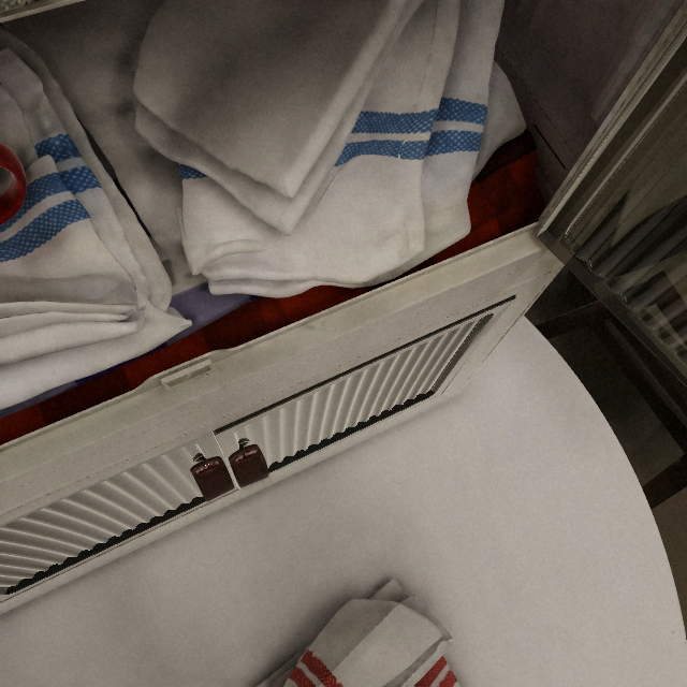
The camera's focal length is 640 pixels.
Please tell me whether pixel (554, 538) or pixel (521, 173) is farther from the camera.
pixel (554, 538)
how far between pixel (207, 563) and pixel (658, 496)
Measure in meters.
0.793
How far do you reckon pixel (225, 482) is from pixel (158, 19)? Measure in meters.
0.272
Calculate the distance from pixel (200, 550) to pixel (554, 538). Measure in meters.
0.319
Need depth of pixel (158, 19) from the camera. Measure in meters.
0.322
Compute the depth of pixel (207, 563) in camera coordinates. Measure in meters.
0.554
